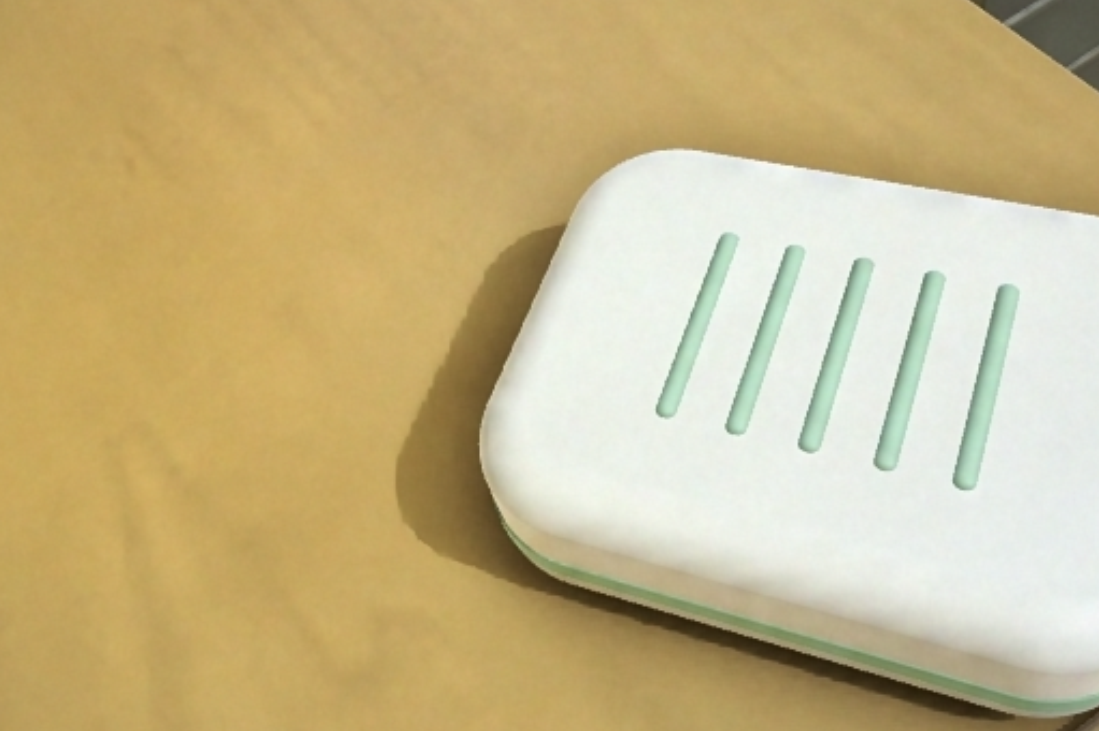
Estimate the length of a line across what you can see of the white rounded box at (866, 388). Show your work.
Real size ≈ 4.2 cm
Edges: (790, 648), (926, 189)
Apparent size = sqrt((926 - 790)^2 + (648 - 189)^2) = 479 px
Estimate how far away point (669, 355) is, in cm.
11.0
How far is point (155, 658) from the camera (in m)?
0.123
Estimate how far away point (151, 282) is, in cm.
15.1
